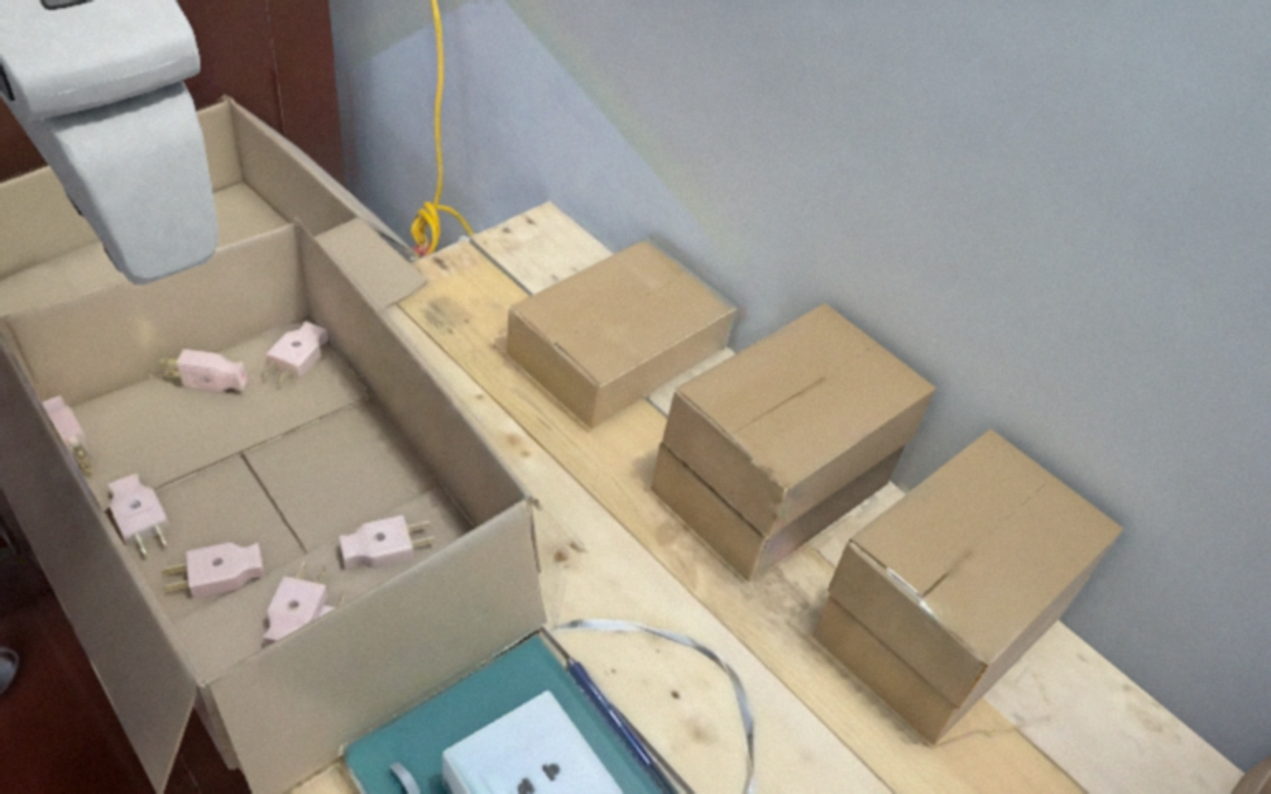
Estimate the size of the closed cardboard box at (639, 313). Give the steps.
Actual size ≈ 15.3 cm
Opposite edges: (533, 378), (699, 277)
Size in pixels = √((699 − 533)² + (378 − 277)²) = 194 px
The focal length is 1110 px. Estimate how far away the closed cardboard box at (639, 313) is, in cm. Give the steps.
Distance from the camera = focal length × actual size ÷ size in pixels = 1110 × 15.3 ÷ 194 = 87.5 cm
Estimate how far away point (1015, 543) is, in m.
0.651
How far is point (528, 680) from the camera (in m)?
0.656
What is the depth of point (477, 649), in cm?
65.5
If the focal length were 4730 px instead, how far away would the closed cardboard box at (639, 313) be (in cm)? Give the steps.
Distance from the camera = focal length × actual size ÷ size in pixels = 4730 × 15.3 ÷ 194 = 373.0 cm
